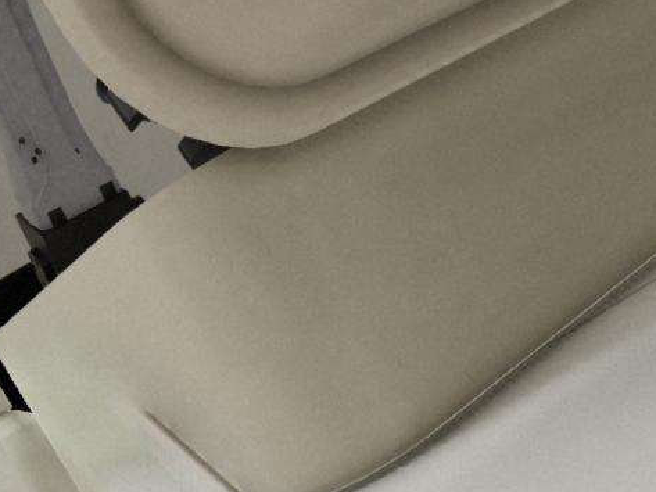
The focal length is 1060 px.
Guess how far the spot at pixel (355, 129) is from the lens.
Around 245 mm
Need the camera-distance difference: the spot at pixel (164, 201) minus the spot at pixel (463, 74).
Around -36 mm
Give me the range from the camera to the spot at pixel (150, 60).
Around 201 mm
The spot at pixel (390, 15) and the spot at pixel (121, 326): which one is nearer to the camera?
The spot at pixel (390, 15)
